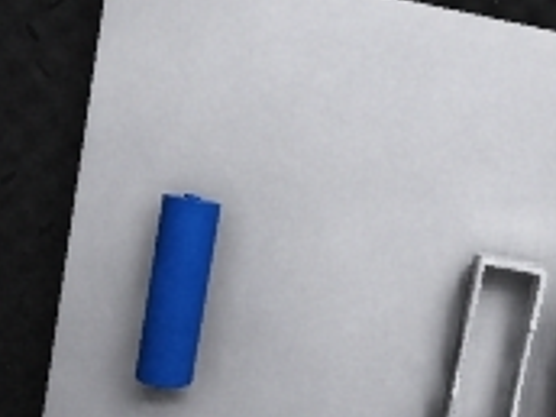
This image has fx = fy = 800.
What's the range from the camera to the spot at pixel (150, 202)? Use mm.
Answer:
231 millimetres
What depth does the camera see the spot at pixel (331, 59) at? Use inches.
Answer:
8.8 inches
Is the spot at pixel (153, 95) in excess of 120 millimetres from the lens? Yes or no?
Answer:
yes
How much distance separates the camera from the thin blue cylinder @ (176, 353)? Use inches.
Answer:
8.5 inches
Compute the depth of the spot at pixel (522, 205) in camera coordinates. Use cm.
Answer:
21.4 centimetres
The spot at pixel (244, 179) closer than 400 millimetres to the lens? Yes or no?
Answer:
yes
